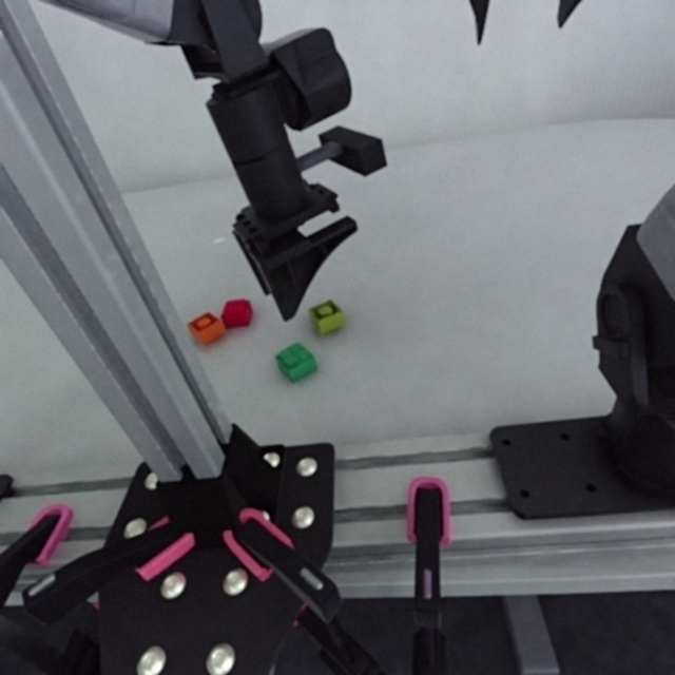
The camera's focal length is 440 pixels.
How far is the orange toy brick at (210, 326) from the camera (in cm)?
53.6
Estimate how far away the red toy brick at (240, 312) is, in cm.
56.0
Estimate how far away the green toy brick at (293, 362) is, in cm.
48.9
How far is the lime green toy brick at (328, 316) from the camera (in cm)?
53.6
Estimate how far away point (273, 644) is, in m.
0.238
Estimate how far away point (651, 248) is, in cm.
21.2
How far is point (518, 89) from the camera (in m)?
0.968
